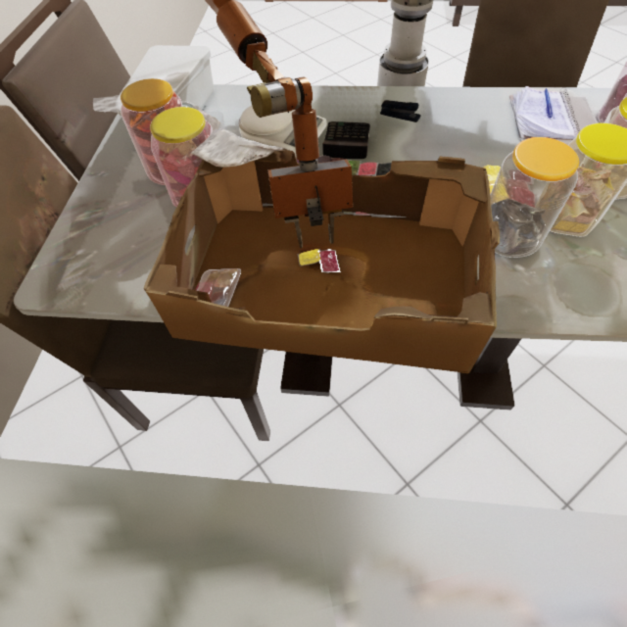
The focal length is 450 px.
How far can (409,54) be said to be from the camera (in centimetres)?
140.1

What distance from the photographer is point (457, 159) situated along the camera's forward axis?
0.89 metres

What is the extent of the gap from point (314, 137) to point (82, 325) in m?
0.80

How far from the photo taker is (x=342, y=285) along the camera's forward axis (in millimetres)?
951

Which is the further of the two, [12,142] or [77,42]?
[77,42]

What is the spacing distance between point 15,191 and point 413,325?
0.94 m

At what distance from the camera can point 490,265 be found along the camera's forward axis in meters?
0.77

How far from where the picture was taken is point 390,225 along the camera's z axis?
1041 mm

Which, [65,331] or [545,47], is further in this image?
[545,47]

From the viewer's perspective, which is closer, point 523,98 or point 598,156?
point 598,156

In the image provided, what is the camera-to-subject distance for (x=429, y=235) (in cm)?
102.0

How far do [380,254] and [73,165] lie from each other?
870 millimetres

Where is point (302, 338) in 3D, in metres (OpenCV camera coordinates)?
(-0.021, 0.046, 0.813)

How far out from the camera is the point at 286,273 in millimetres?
974

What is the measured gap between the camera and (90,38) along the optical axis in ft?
4.17

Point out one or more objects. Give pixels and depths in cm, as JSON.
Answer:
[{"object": "spiral notebook", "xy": [530, 106], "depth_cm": 126.2}, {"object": "black calculator", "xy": [343, 141], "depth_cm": 118.6}]

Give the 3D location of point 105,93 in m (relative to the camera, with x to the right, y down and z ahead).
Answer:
(-0.614, -0.649, 1.316)

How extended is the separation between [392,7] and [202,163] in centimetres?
83.8
